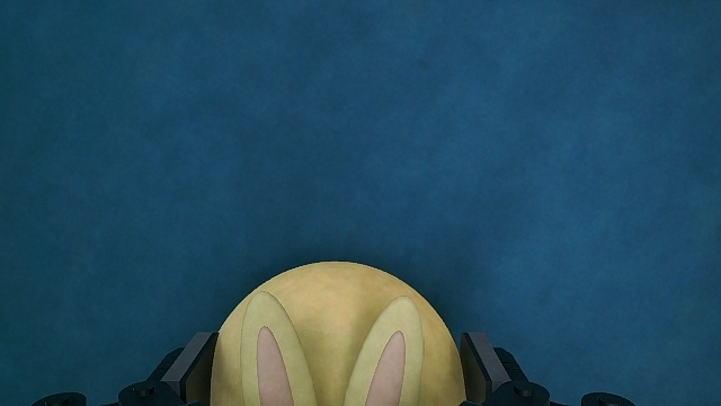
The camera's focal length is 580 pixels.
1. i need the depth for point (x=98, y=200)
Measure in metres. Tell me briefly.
Close to 0.222m.
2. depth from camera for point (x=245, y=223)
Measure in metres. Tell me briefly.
Estimated at 0.223m.
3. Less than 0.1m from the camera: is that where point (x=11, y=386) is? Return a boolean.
False
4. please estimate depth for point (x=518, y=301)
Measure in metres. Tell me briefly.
Around 0.228m.
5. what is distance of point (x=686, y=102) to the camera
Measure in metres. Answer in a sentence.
Its depth is about 0.216m.
